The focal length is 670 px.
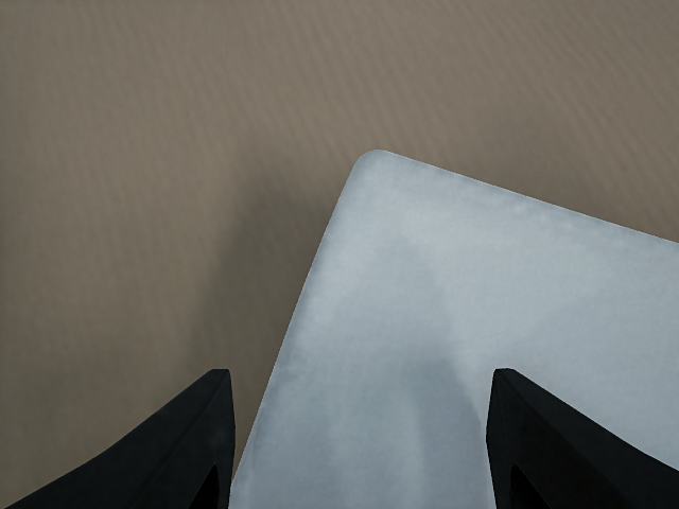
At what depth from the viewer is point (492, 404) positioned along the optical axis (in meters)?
0.10

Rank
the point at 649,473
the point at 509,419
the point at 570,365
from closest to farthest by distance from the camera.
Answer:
the point at 649,473 → the point at 509,419 → the point at 570,365

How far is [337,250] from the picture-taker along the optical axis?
0.12m

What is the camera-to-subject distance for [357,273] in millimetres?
122

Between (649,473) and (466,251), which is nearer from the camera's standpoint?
(649,473)

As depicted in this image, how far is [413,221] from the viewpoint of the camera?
12.5 centimetres

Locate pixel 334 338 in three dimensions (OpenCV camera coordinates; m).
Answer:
(-0.001, 0.015, 0.118)

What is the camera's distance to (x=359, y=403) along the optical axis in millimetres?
114

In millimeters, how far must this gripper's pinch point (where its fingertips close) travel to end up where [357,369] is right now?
12

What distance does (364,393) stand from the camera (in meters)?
0.12

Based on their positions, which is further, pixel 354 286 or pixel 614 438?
pixel 354 286

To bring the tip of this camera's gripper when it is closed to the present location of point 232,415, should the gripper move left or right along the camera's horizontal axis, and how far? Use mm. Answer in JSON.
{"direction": "left", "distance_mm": 20}

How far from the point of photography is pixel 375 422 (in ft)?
0.37

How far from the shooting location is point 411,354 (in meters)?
0.12

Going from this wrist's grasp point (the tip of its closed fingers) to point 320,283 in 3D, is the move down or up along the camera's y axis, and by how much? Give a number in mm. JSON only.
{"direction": "up", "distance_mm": 18}

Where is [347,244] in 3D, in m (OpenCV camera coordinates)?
(0.001, -0.002, 0.124)

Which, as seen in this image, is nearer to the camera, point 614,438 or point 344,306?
point 614,438

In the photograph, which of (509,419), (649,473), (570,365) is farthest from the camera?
(570,365)

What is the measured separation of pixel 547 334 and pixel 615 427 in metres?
0.02

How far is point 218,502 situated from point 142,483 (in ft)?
0.11

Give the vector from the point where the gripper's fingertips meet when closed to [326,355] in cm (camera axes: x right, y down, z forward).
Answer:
(-0.6, -0.5, 1.2)

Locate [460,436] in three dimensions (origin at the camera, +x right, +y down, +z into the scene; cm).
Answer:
(2.0, 3.1, 11.2)

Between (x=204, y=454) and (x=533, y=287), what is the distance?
0.219 ft

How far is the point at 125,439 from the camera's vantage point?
0.238ft
